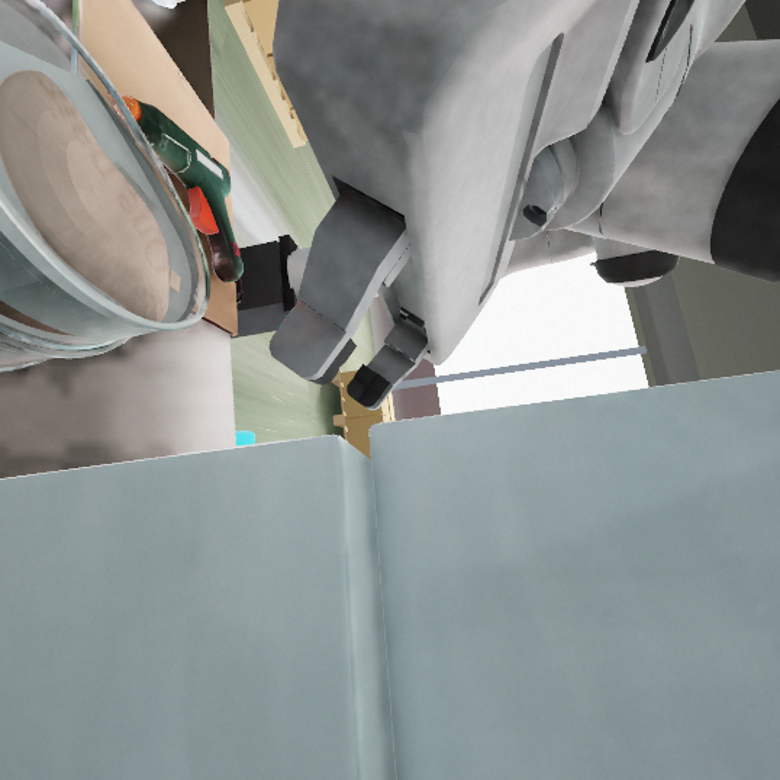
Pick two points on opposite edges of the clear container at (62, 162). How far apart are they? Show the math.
Real span ≈ 16.3 cm
Edge pixels: (62, 21), (62, 349)
Span in pixels = 349 − 21 = 328 px
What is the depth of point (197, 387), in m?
0.438
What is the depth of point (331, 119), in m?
0.070
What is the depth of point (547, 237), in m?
0.622
